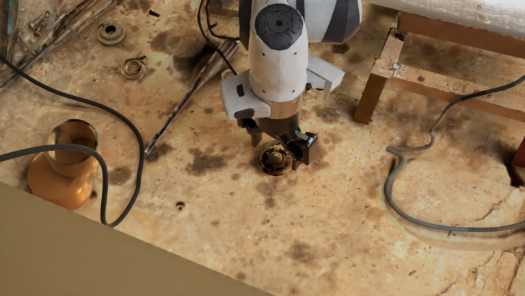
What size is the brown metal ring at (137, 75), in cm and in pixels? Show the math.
Physical size ≈ 4.5 cm
Edges: (121, 71), (145, 66)
Size in the image = √((145 − 121)² + (71 − 66)²) = 25 px
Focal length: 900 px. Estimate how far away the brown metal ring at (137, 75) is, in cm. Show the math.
Depth = focal length × physical size ÷ size in the image = 900 × 4.5 ÷ 25 = 162.0 cm
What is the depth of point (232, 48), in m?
1.65
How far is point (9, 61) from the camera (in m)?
1.62
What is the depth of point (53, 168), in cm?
145.1
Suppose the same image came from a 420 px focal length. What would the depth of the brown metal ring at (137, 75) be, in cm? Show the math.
Depth = focal length × physical size ÷ size in the image = 420 × 4.5 ÷ 25 = 75.6 cm
